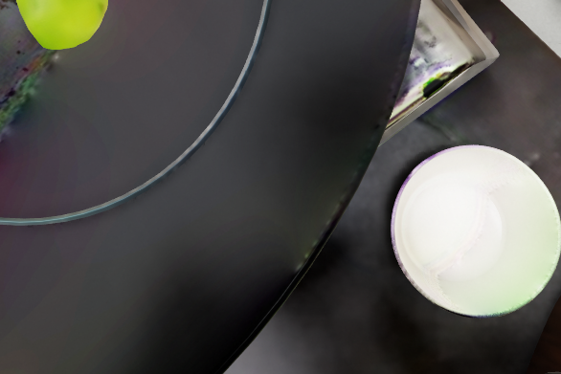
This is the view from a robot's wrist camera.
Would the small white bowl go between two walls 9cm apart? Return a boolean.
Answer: false
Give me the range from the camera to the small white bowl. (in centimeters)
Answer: 37.0cm
